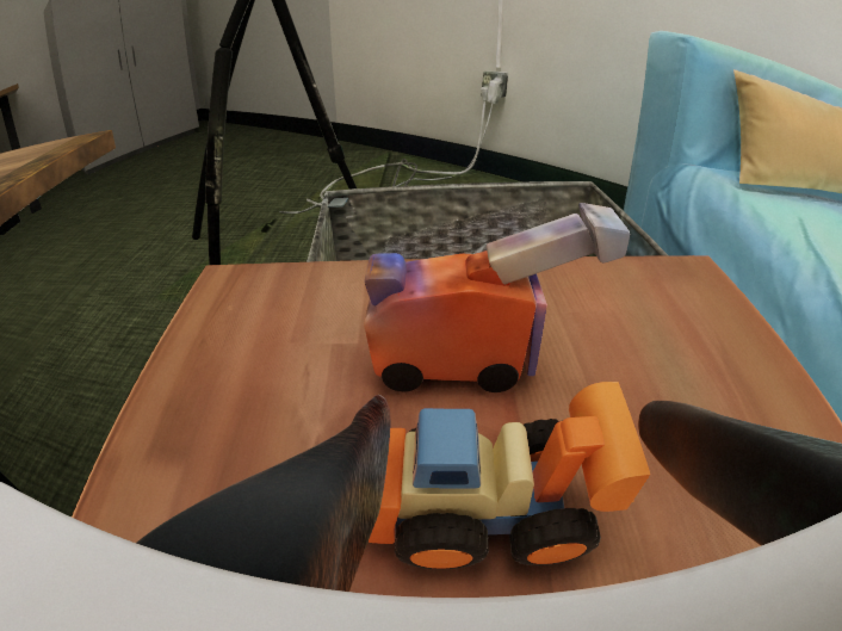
Query: State the lateral offset of the point at [375, 309] with respect to the gripper tips. In cm, please. Answer in JSON. Use signs: + is right.
Result: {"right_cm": -5.8}
Query: relative position of the point at [475, 265] wrt fingertips in gripper coords
In cm, please. Answer in JSON. Count right and up and forward as positive.
Result: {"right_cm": -1.3, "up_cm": 5.1, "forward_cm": 5.2}
Query: Along the approach vector, what's the offset from the TCP to the point at [202, 462] in cm? Answer in JSON.
Result: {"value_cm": 3.2}
Query: The point at [202, 462] is to the right of the end effector, true? Answer in JSON.
Result: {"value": false}
Query: Does pointing the jaws straight at the point at [375, 309] require an upward or a downward shift in the gripper camera image? Answer in JSON.
Result: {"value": "up"}
Query: wrist cam: the point at [202, 462] above or below the jaws' center line, how far
In cm, please. Answer in JSON. Positive means up.
Result: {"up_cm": -4.5}
